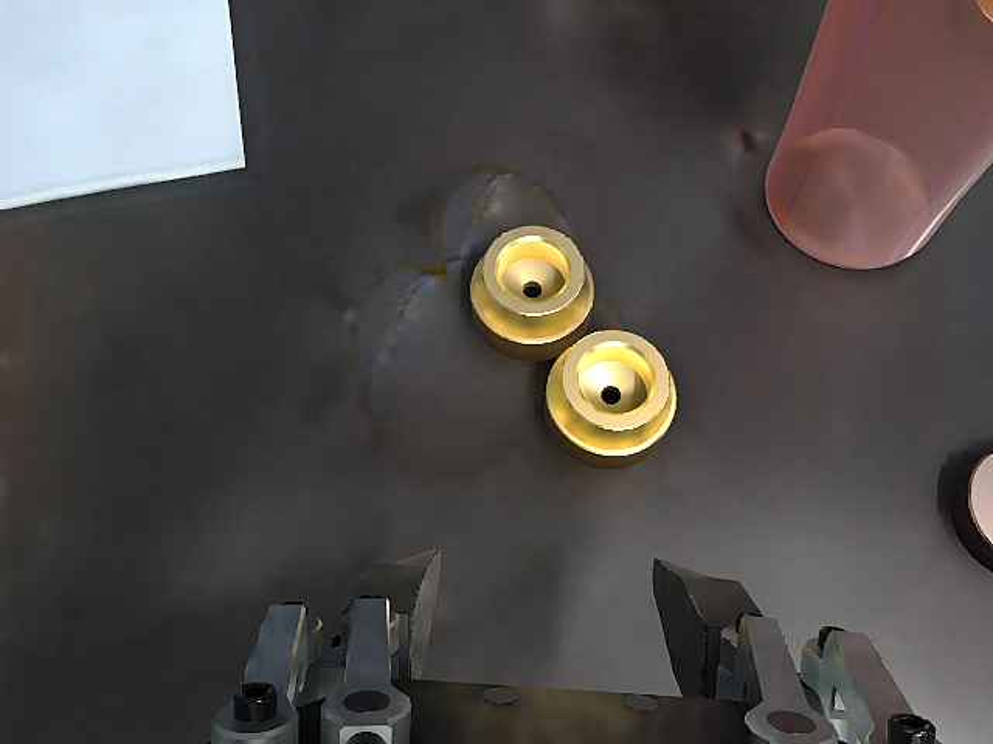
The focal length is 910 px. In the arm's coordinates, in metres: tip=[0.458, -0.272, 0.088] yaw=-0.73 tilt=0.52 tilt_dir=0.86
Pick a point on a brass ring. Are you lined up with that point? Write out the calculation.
Brass ring: at (632, 369)
Where the gripper would land: (538, 600)
Offset right in the image ≈ 0.026 m
Offset up in the image ≈ 0.070 m
Image right, in the arm's axes = (cos(yaw), sin(yaw)) = (cos(-0.73), sin(-0.73)) = (0.745, -0.667)
Image up, in the arm's axes = (-sin(yaw), cos(yaw)) = (0.667, 0.745)
Move = offset right × image right + offset up × image up = 0.026 × (0.745, -0.667) + 0.070 × (0.667, 0.745) = (0.066, 0.035) m
New position = tip + move = (0.458, -0.272) + (0.066, 0.035) = (0.524, -0.237) m
Distance to move = √(0.066² + 0.035²) = 0.075 m
Lined up (within 0.02 m)? 0.075 ≥ 0.02, so no
